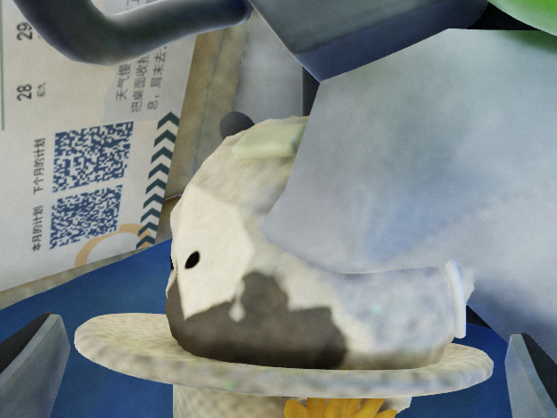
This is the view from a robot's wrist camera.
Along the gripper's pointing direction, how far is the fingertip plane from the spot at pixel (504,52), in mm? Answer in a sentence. The approach depth from the fingertips to the spot at pixel (504,52) is about 12 mm.
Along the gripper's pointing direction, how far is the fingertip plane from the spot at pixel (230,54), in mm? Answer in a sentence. The approach depth from the fingertips to the spot at pixel (230,54) is about 82 mm.
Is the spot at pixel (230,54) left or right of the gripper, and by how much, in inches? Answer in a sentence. The side offset from the fingertips to the spot at pixel (230,54) works out to 0.9 in left.
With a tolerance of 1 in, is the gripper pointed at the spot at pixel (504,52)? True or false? false
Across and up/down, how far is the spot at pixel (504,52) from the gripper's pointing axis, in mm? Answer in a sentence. To line the gripper up with the spot at pixel (504,52) in its own frame, it should move 36 mm right and 54 mm up.
